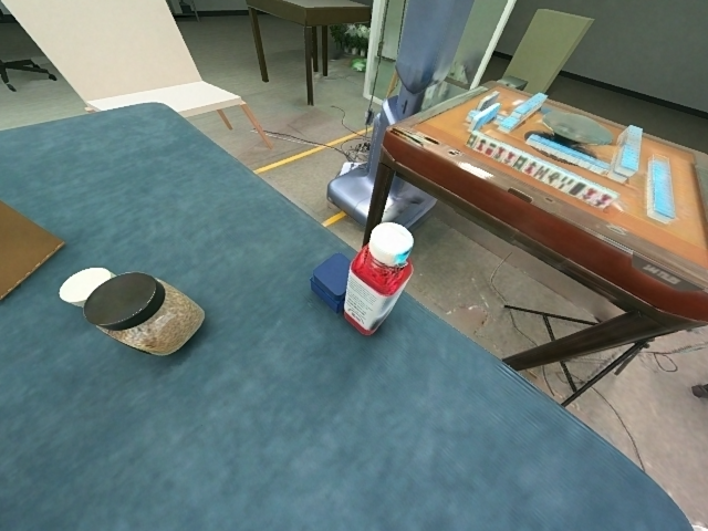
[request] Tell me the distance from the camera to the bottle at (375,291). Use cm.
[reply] Approximately 23.1 cm.
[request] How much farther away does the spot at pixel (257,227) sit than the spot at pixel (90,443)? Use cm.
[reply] Approximately 20.1 cm.
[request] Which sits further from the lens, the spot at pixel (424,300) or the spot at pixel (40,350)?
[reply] The spot at pixel (424,300).
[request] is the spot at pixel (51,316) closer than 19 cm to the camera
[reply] No.
